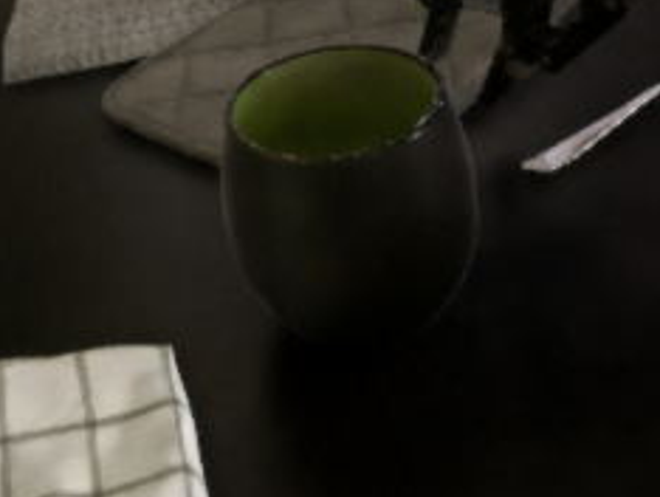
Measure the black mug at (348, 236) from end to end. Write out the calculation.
Actual size ≈ 12.9 cm
Endpoints: (348, 45), (348, 352)
Size in the image = 352 − 45 = 307 px
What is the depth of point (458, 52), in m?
0.620
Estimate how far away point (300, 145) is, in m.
0.482
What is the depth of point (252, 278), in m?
0.433
